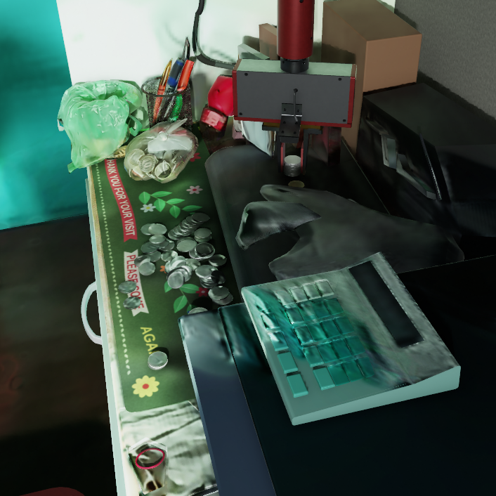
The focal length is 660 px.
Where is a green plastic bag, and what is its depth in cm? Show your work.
Position in the image: (97, 122)
Edges: (92, 81), (110, 155)
Size in the image = sqrt((110 - 92)^2 + (155 - 81)^2) = 76 px
Real size ≈ 12.8 cm
Distance = focal length * real size / size in the image = 660 * 12.8 / 76 = 111.2 cm
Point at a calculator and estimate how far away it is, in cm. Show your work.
Position in the image: (379, 360)
Edges: (266, 359), (426, 318)
Size in the image = sqrt((426 - 266)^2 + (359 - 318)^2) = 165 px
Real size ≈ 12.2 cm
Distance = focal length * real size / size in the image = 660 * 12.2 / 165 = 48.8 cm
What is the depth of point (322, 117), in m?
0.88
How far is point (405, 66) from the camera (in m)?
0.97
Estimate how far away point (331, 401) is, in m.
0.45
